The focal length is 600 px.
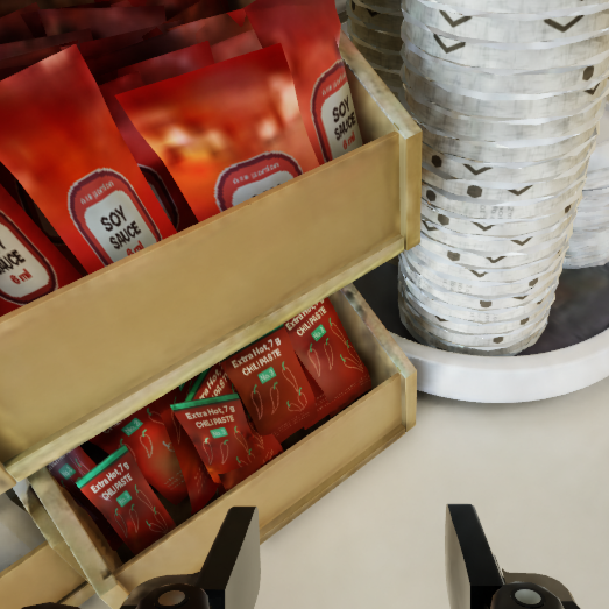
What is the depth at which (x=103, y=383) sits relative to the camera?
7.09 inches

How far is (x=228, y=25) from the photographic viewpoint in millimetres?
214

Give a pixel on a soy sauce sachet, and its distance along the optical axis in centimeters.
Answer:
[71, 119], 15.7 centimeters

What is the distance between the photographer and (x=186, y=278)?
177 millimetres

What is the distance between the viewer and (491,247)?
0.869 ft

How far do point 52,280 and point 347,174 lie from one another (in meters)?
0.094

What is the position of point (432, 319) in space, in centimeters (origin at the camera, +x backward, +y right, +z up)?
(-31.4, 6.9, -0.8)

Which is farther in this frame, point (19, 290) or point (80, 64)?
point (19, 290)

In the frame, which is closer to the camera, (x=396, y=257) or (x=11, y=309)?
(x=11, y=309)

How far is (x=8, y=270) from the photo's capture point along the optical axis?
6.78 inches

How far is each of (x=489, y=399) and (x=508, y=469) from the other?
1.49 inches

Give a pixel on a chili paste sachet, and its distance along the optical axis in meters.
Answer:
[142,509], 0.246 meters

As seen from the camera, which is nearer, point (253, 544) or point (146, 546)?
point (253, 544)

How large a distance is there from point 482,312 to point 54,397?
200 mm

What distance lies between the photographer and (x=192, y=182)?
17.6cm

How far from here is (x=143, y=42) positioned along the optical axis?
20.5 cm

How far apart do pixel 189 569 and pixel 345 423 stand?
0.095 metres

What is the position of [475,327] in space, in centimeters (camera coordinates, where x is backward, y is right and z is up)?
(-30.3, 9.0, -1.2)

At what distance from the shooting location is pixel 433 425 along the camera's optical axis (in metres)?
0.323
